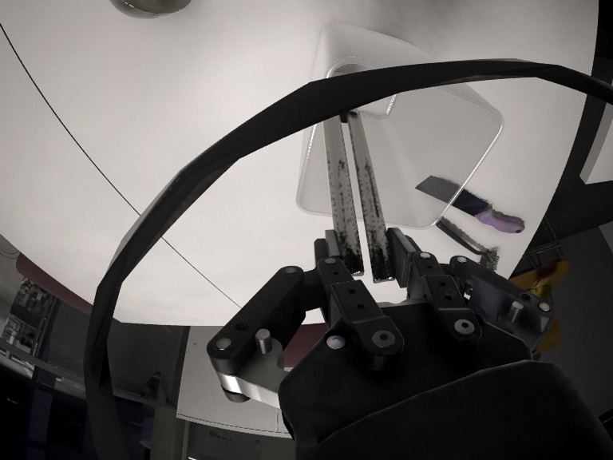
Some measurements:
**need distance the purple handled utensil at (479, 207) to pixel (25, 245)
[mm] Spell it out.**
One thousand two hundred twenty-five millimetres

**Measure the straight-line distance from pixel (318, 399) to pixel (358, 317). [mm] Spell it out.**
Twenty-nine millimetres

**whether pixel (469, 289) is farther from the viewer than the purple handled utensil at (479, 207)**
Yes

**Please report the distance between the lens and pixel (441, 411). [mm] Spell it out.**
Thirty-one millimetres

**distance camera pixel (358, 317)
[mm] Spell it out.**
Eighty millimetres

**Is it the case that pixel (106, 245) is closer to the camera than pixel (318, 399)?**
No

